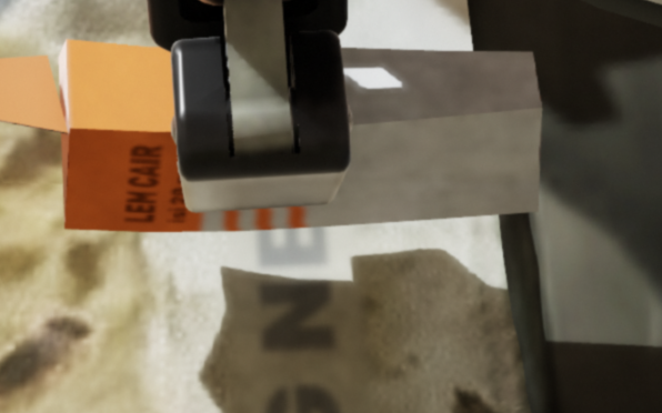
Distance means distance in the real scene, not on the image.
distance from the spot at (484, 316) to the spot at (413, 178)? Answer: Approximately 5.5 centimeters.
So how far is the spot at (592, 299) from the spot at (169, 197)? Answer: roughly 11.0 centimeters
For this image, determine the depth of the spot at (324, 157). Answer: Roughly 32.0 centimeters from the viewpoint.
Estimate the real-world distance between the spot at (306, 229) and the spot at (324, 157). Answer: Approximately 14.7 centimeters.
For this image, determine the depth of the spot at (413, 178). Answer: 41.6 centimeters.
Say the depth of the spot at (306, 229). Answer: About 46.6 centimeters from the camera.
